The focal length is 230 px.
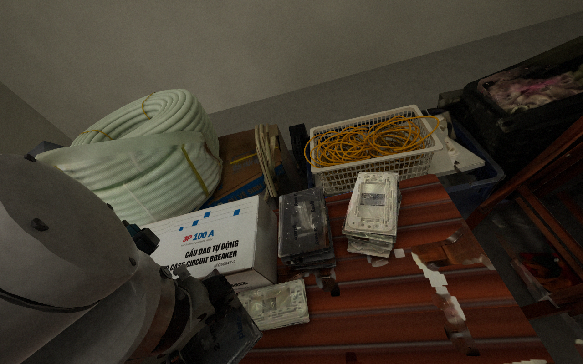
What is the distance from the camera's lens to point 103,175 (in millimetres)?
669

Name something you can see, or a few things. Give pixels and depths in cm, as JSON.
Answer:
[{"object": "folding wooden chair", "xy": [557, 175], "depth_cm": 64.2}, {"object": "gray wall plate packet", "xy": [298, 223], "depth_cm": 39.9}, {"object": "white wall plate packet", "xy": [367, 207], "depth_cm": 37.8}, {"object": "yellow cable coil", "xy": [358, 155], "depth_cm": 77.4}]

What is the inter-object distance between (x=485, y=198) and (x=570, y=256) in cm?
26.4

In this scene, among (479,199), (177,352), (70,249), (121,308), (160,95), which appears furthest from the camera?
(160,95)

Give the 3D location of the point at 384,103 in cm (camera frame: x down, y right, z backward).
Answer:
(-55.5, 66.2, -161.2)

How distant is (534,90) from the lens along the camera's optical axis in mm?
704

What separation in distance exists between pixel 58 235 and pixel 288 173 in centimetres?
89.6

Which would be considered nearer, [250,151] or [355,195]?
[355,195]

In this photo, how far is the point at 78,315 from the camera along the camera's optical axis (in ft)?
0.320

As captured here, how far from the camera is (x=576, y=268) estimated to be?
0.554 m

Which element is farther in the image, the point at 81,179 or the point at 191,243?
the point at 81,179

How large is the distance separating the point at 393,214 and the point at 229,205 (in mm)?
308

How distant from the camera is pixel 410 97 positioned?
5.161 ft

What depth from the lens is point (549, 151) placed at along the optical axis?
24.72 inches

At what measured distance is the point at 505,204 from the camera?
2.801 ft

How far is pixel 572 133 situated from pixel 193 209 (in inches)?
44.23

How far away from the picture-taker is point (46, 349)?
0.433 ft

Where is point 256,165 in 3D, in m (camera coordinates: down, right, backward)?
(-0.069, -0.144, -0.935)
